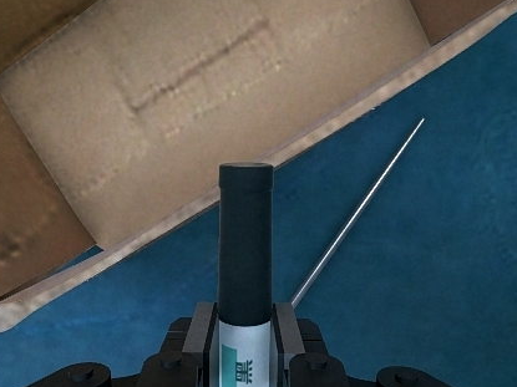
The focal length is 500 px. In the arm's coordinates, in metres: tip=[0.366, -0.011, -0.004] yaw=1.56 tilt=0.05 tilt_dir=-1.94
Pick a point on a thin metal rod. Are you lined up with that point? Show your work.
Thin metal rod: pixel (358, 212)
Spot straight below the gripper: (245, 330)
Error right in the picture ≈ 0.058 m
Error up in the picture ≈ 0.015 m
Picture right, in the arm's axes = (cos(yaw), sin(yaw)) = (cos(1.56), sin(1.56)) = (0.011, 1.000)
Picture up, in the arm's axes = (-sin(yaw), cos(yaw)) = (-1.000, 0.011)
Move = error right · picture right + error up · picture up = 0.058 · (0.011, 1.000) + 0.015 · (-1.000, 0.011) = (-0.014, 0.058) m
New position = tip + move = (0.366, -0.011) + (-0.014, 0.058) = (0.352, 0.047) m
Length of the move = √((-0.014)² + 0.058²) = 0.060 m
Lined up (within 0.02 m)? 0.060 ≥ 0.02, so no
